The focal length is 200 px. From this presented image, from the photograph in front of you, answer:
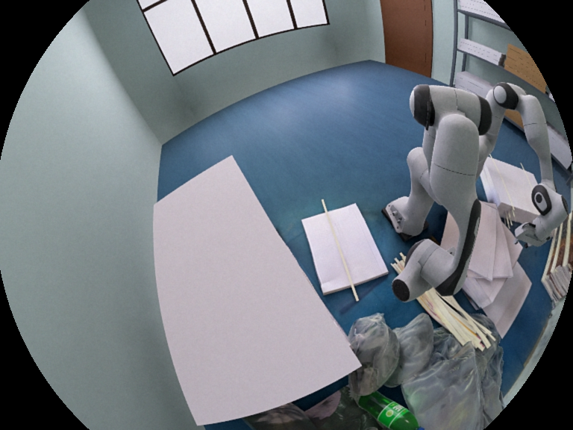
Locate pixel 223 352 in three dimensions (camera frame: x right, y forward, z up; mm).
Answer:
(-140, 359, -306)

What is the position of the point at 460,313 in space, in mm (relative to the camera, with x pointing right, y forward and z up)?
(728, 542, -410)

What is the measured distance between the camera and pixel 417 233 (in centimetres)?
80.3

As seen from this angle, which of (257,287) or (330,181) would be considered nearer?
(257,287)

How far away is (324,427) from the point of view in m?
0.39

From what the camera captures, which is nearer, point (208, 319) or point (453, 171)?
point (453, 171)

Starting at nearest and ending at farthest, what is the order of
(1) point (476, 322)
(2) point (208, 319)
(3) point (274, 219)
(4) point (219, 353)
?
1. (4) point (219, 353)
2. (2) point (208, 319)
3. (1) point (476, 322)
4. (3) point (274, 219)

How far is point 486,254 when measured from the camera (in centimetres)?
53.7

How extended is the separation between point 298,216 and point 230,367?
824 millimetres

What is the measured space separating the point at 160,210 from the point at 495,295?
143.7cm

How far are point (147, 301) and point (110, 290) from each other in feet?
0.82

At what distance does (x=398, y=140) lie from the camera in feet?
4.08

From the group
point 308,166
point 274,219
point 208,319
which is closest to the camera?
point 208,319

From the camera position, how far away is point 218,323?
0.40 meters

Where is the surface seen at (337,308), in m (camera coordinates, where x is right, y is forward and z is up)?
(0.211, 0.752, -0.387)

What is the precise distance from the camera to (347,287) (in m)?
0.79

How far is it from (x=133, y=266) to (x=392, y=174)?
1.58 meters

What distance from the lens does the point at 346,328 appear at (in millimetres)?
693

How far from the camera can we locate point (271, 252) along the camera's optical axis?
483 mm

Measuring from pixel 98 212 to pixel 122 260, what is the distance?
0.946 ft

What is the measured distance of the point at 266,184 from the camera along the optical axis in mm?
1271

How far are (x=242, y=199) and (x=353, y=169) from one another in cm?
82.2

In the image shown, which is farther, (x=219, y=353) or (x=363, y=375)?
(x=363, y=375)
